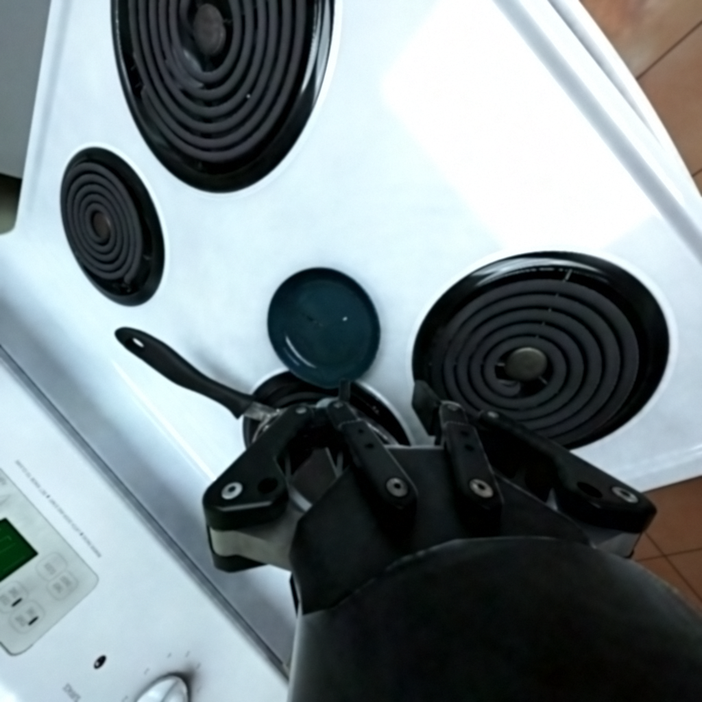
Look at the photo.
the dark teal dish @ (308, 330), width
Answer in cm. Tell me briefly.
Approximately 12.7 centimetres.

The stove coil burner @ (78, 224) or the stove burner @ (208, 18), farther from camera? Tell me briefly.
The stove coil burner is further away.

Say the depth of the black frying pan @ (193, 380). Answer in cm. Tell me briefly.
It's about 21.7 centimetres away.

